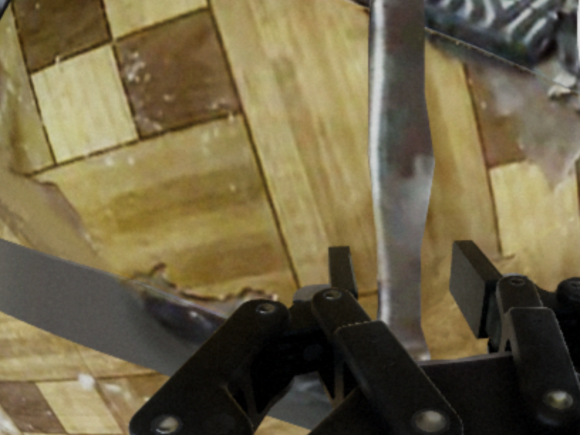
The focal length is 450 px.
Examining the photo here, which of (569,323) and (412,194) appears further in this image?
(412,194)

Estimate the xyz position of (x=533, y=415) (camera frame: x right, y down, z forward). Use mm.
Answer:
(44, 37, 68)

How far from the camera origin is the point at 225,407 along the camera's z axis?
8.3cm

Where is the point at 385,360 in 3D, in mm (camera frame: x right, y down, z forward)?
(19, 30, 87)

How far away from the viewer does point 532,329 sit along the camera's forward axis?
3.55 inches

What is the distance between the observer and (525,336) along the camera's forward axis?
88mm

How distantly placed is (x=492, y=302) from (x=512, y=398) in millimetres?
53

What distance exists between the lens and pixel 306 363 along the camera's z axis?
121 millimetres

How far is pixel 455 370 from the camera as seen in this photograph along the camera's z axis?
0.298 feet

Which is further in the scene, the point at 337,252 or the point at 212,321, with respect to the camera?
the point at 212,321

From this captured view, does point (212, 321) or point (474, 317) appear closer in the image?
point (474, 317)

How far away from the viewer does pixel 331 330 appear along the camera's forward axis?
10.8 cm

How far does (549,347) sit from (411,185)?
0.329ft

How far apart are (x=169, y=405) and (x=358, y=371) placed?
3.9cm

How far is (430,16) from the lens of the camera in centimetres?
15.6

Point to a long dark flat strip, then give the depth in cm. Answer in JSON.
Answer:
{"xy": [178, 331], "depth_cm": 20.7}

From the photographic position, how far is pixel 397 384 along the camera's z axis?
3.14 inches

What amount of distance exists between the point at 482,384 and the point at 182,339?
0.512ft
